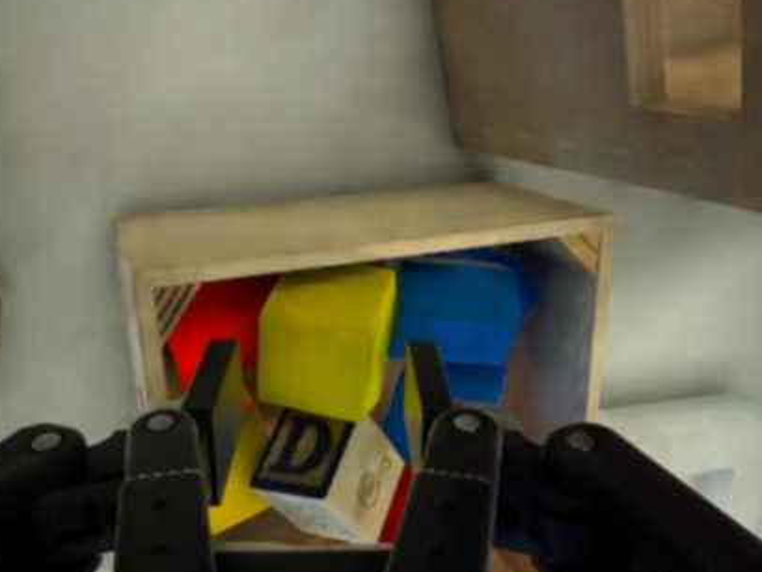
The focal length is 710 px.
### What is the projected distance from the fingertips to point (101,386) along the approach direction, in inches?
About 1.7 inches

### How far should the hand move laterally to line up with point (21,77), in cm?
Left 8.1 centimeters

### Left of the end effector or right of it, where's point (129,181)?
Left

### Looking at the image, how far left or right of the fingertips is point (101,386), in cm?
Left 7.1 centimeters

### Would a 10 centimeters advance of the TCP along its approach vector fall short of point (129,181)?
No

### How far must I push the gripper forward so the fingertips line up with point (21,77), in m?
About 0.045 meters

